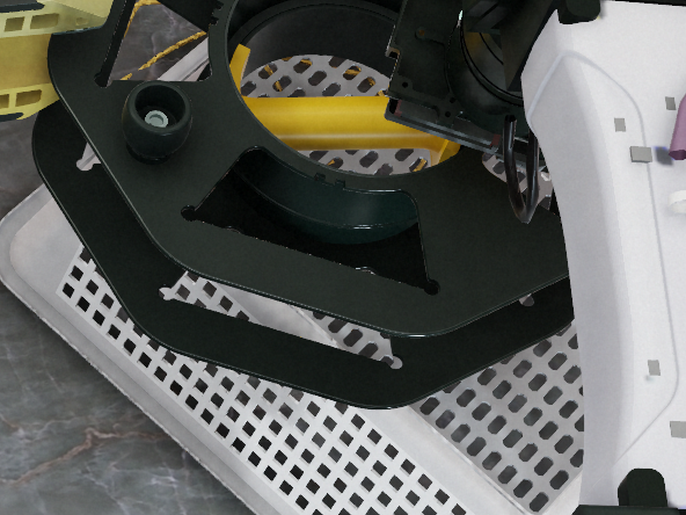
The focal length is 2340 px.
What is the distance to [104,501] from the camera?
1.139 m

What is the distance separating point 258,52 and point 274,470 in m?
0.220

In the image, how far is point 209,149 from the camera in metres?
0.972

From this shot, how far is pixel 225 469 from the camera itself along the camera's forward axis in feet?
3.792

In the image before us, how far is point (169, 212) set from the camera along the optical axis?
0.952 meters

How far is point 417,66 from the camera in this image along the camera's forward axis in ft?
3.113

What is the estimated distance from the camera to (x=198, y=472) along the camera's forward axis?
3.796 ft

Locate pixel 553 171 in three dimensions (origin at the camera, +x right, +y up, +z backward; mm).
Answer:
(69, 28, -769)

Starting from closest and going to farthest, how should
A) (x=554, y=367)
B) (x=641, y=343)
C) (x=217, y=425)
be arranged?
1. (x=641, y=343)
2. (x=217, y=425)
3. (x=554, y=367)

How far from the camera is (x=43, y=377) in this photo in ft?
3.817

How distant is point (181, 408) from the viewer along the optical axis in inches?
45.53

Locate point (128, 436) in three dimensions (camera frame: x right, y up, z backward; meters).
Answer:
(-0.106, -0.088, -1.158)

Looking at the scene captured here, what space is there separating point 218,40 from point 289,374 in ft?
0.478

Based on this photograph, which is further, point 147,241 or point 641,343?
point 147,241

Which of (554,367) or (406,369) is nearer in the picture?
(406,369)

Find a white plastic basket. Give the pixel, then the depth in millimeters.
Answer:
(17, 258), 1177 millimeters

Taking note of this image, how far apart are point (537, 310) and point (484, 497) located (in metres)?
0.092

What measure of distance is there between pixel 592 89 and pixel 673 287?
74mm
